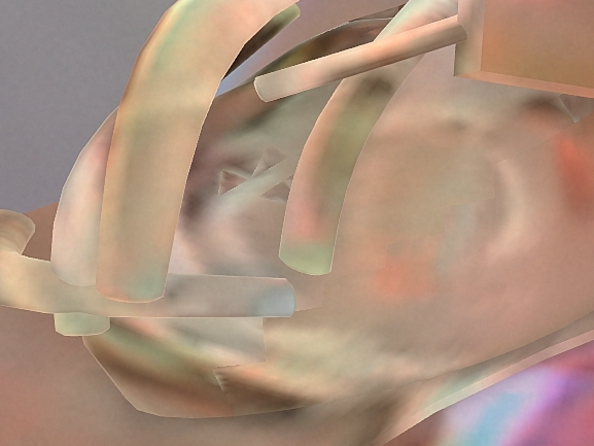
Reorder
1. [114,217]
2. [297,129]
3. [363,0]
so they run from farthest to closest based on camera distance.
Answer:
[363,0] > [297,129] > [114,217]

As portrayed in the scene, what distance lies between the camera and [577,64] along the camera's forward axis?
1.883 ft

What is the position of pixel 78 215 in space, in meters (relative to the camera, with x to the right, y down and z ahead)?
(-0.030, -0.001, 0.577)

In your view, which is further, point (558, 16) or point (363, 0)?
point (363, 0)

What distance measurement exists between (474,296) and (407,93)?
31mm

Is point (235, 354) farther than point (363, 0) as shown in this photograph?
No

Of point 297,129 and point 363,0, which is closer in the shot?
point 297,129

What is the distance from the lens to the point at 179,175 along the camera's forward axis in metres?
0.568

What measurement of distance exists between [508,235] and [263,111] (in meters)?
0.040

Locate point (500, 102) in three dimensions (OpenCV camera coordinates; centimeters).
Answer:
(3.0, -1.8, 61.0)

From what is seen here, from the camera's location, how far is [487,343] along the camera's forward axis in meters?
0.621

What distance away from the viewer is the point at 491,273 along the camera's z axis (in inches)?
24.01

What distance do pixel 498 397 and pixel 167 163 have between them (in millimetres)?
83

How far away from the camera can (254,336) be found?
598 millimetres

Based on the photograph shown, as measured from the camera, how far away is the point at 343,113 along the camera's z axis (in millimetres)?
575

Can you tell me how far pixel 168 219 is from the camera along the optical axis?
565mm

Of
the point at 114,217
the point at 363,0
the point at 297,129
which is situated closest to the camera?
the point at 114,217

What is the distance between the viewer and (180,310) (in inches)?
22.62

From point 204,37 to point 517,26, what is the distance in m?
0.043

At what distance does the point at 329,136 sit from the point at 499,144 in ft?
0.138

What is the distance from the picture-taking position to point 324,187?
0.570 meters

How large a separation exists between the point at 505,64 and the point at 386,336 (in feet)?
0.169

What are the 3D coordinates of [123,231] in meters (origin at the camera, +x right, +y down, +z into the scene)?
(-0.023, 0.001, 0.564)
